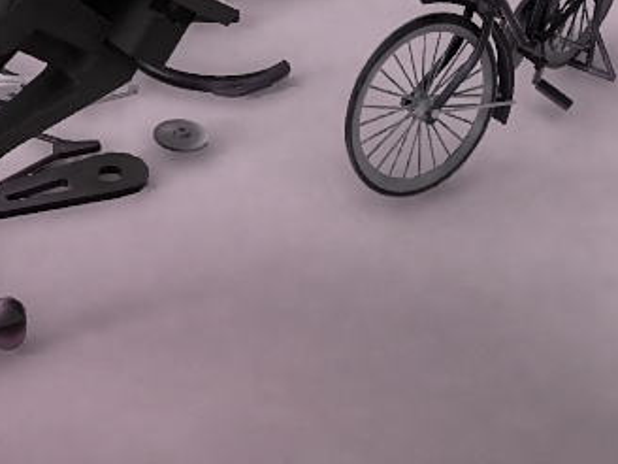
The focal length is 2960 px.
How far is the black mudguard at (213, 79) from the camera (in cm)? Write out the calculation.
Physical span: about 4.5 cm
Edges: (156, 80), (282, 78)
Span in the image = sqrt((282 - 156)^2 + (80 - 78)^2) = 126 px
Distance = focal length * physical span / span in the image = 2960 * 4.5 / 126 = 105.7 cm
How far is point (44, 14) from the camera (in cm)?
84.2
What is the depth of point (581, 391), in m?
0.916
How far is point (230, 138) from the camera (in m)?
1.031
